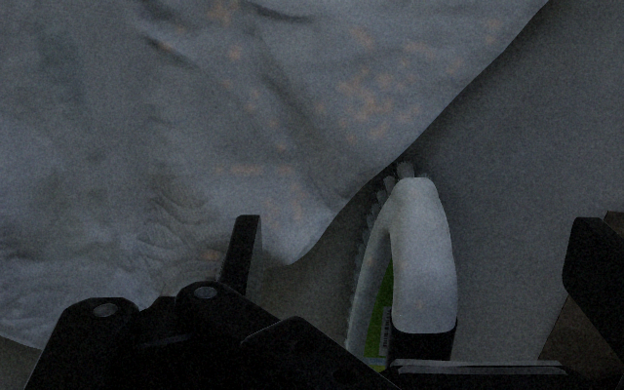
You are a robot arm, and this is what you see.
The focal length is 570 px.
<question>What translation of the gripper, in its own frame, lands the fingertips on the spot at pixel (344, 312)? [centimetres] No need to be exact. Say it as you would aloud.</question>
<answer>One centimetre left, then seven centimetres down, then six centimetres forward.</answer>
<question>Find the left/right offset of the spot at pixel (15, 120) relative to the tips of the gripper. [centimetres] No need to be exact. Say it as you would aloud.</question>
<answer>Thirteen centimetres left.</answer>
<question>left or right of the jaws: the spot at pixel (547, 351)</question>
<answer>Right.</answer>
<question>Suppose you drive the end effector forward by 3 centimetres. Would you still come up short of the spot at pixel (547, 351)? True or false?</question>
<answer>True.</answer>
<question>Moving forward 7 centimetres along where it's aimed, does the hand stay short of the spot at pixel (15, 120)? True or false?</question>
<answer>False.</answer>
